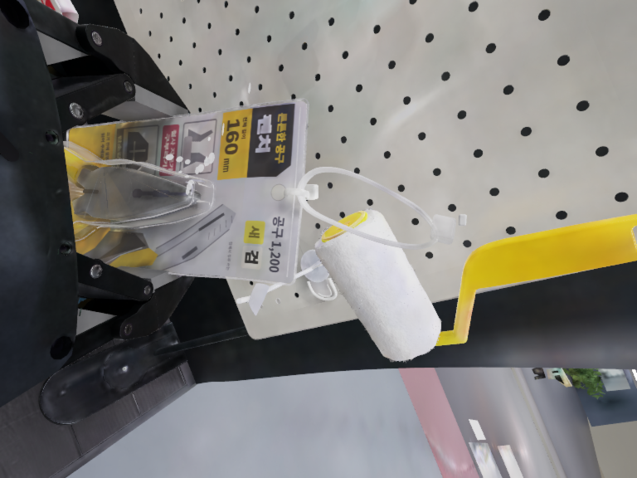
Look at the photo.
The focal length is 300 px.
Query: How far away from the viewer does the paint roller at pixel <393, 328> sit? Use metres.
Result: 0.155
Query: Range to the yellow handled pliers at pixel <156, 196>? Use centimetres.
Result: 12.0
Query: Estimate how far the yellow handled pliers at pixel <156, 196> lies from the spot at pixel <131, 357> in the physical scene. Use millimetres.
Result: 491
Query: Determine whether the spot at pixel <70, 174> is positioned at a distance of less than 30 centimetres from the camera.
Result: Yes.
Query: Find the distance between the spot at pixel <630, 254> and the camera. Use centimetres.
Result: 11.6
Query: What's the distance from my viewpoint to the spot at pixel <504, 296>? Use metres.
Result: 0.262
